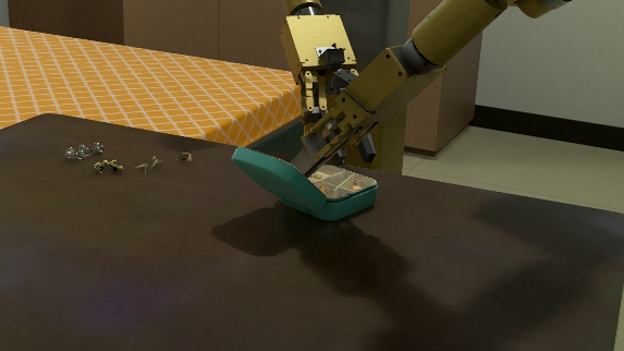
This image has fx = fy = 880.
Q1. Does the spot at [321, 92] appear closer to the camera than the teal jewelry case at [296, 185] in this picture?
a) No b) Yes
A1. a) No

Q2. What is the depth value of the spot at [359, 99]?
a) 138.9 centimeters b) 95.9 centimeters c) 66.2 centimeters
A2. b) 95.9 centimeters

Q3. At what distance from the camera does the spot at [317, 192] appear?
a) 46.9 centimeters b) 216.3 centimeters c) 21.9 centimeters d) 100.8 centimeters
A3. d) 100.8 centimeters

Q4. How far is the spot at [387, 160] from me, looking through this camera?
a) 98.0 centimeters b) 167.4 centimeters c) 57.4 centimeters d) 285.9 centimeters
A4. b) 167.4 centimeters

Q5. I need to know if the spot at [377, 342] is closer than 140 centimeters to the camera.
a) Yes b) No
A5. a) Yes

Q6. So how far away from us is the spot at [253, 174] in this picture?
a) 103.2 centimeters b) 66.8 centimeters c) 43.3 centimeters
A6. a) 103.2 centimeters

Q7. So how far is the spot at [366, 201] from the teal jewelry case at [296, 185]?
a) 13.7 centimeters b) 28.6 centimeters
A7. a) 13.7 centimeters

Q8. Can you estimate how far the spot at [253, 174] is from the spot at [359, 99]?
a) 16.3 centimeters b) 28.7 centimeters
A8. a) 16.3 centimeters

